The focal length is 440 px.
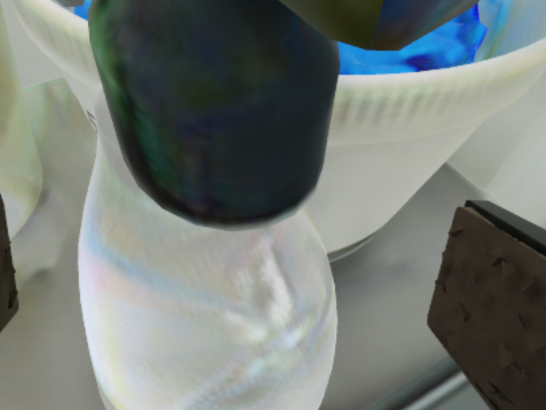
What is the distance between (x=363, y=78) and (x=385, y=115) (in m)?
0.014

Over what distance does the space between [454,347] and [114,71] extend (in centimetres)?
6.9

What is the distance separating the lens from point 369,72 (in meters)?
0.168

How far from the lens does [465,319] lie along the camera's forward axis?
75 mm

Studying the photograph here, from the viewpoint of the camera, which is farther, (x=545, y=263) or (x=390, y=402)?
(x=390, y=402)

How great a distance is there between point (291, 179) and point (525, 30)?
0.555 ft

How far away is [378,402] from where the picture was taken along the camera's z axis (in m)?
0.164

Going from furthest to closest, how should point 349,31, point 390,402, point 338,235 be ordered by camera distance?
point 338,235, point 390,402, point 349,31

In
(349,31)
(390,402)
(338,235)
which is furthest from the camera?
(338,235)

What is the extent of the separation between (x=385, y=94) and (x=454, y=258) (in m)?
0.047

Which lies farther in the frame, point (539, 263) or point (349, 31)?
point (539, 263)

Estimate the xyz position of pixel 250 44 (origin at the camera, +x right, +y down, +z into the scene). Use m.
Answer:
(-0.003, -0.016, 0.046)

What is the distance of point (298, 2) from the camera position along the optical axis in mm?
31

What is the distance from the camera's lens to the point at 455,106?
0.124 metres

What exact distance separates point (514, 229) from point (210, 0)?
5.4 centimetres

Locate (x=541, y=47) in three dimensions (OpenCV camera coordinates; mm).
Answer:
(68, -40, 125)

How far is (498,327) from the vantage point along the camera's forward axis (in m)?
0.067

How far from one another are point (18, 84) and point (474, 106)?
0.186m

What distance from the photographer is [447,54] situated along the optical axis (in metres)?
0.186

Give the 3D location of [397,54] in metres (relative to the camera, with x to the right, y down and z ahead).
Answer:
(0.048, -0.059, 0.188)

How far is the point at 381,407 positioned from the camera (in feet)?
0.521

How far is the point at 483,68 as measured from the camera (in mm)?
117

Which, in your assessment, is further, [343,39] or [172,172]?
[172,172]
